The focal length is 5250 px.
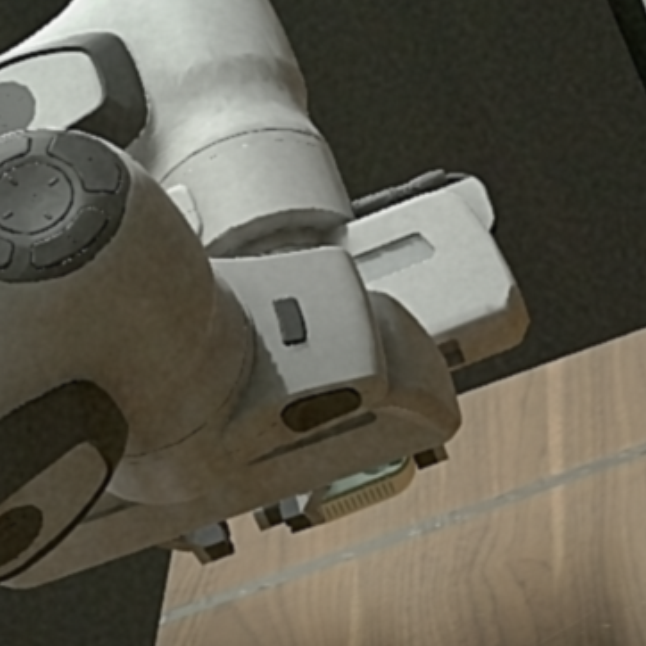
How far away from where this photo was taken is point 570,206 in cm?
402.0

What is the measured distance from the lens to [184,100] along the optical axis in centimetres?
238.2

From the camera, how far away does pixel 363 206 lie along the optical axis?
2.375 metres

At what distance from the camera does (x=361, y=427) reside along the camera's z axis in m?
2.081

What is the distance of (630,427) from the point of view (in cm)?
271.9

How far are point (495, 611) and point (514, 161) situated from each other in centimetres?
151.8

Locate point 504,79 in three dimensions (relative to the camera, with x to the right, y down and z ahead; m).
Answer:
(0.138, -0.185, 3.995)

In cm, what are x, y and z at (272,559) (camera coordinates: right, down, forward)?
(-2.7, 12.3, 273.8)

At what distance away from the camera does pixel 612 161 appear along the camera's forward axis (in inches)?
157.98

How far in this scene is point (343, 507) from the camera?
231.3cm

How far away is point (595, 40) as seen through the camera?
13.086ft

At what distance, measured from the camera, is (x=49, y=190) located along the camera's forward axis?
1.918 metres

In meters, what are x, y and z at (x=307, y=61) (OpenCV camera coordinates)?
(-0.012, -0.199, 3.997)
